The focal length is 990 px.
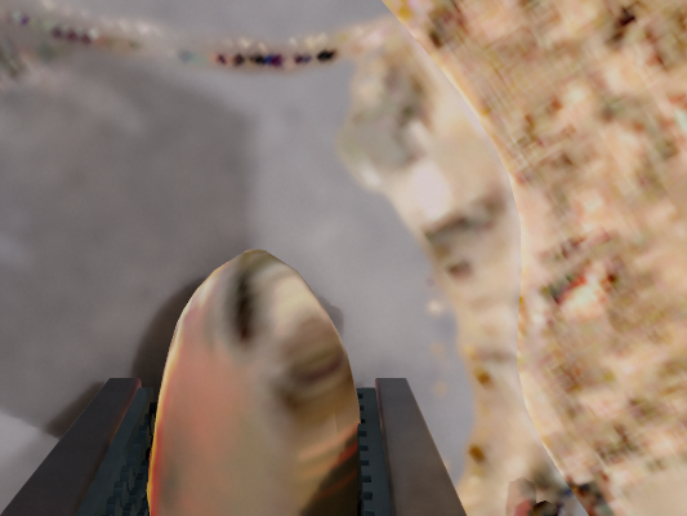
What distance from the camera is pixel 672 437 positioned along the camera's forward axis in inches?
6.37

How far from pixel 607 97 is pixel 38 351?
9.8 centimetres

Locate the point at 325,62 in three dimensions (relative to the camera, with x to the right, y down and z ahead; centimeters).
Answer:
(-0.3, -3.0, 15.0)

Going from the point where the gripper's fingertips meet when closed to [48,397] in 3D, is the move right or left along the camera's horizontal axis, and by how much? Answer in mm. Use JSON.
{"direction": "left", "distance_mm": 36}

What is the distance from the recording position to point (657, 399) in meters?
0.159

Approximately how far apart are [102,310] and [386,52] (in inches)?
2.40

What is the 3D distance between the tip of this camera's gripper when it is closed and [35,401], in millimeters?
42

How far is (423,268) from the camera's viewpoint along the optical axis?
159 millimetres

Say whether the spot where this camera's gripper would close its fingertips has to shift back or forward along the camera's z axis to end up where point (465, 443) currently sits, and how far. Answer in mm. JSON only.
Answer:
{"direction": "forward", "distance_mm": 20}

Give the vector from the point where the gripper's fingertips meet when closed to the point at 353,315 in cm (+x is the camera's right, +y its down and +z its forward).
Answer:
(1.4, -2.1, 1.4)

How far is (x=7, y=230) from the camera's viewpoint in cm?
15.6

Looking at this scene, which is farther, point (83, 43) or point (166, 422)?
point (83, 43)

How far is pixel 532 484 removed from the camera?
16.8 cm

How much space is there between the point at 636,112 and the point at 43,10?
0.295 feet

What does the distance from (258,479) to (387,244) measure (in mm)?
48

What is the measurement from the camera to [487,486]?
16.8cm

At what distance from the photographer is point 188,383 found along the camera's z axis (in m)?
0.127

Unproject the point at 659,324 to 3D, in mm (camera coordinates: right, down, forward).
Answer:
(50, 10, 156)

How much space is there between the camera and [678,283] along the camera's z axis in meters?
0.154

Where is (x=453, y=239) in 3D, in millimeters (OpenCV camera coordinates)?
(17, -3, 158)

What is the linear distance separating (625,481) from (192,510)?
0.253 feet

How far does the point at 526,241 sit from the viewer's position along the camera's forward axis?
0.517ft

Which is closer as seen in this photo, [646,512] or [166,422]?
[166,422]

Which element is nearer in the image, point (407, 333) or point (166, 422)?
point (166, 422)

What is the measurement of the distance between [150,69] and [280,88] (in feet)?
0.066
